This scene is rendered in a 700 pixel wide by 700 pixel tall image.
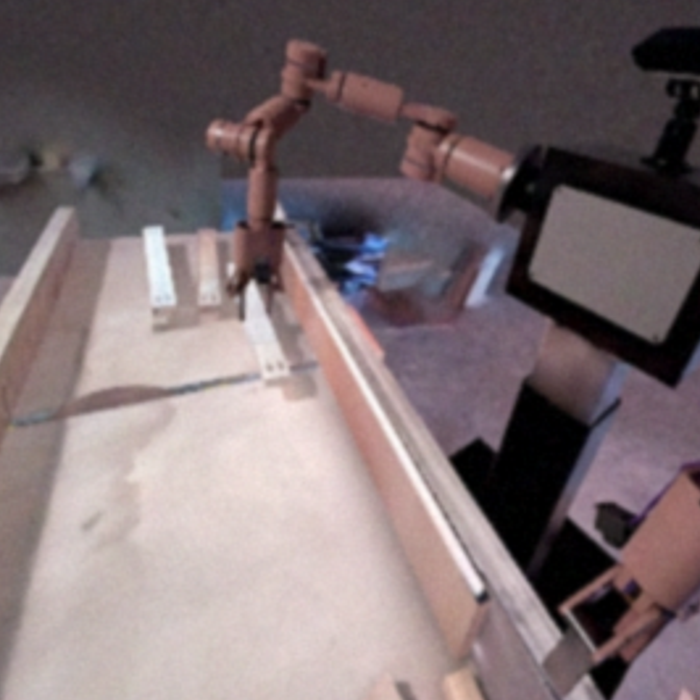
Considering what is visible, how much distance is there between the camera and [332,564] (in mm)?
588

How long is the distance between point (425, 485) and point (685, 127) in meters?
0.59

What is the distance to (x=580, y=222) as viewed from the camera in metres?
0.62

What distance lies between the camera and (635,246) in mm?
574

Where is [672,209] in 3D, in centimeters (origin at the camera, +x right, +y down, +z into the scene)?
(43.0, -19.8, 52.2)

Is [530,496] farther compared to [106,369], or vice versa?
[530,496]

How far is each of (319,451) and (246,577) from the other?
18.4 centimetres

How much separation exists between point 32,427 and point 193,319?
0.32 meters

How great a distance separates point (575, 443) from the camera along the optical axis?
2.682 ft

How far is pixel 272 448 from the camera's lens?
2.286 ft

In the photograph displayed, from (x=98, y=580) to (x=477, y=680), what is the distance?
405 millimetres

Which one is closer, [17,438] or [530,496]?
[17,438]

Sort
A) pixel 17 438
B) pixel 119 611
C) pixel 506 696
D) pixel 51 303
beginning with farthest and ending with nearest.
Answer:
pixel 51 303 → pixel 17 438 → pixel 119 611 → pixel 506 696

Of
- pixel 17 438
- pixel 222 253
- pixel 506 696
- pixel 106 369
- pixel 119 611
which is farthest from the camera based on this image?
pixel 222 253

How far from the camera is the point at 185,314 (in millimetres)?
921

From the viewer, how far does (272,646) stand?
0.53 m

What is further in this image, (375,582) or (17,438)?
(17,438)

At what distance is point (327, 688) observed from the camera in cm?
50.7

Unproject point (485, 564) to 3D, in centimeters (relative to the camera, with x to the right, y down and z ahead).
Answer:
(13.4, 18.8, 48.6)

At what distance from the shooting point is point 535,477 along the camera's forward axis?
0.92 m

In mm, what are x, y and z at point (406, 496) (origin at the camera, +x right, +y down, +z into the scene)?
(69, 151, 575)

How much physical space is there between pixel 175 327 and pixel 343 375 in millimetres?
380

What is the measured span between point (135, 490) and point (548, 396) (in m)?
0.69
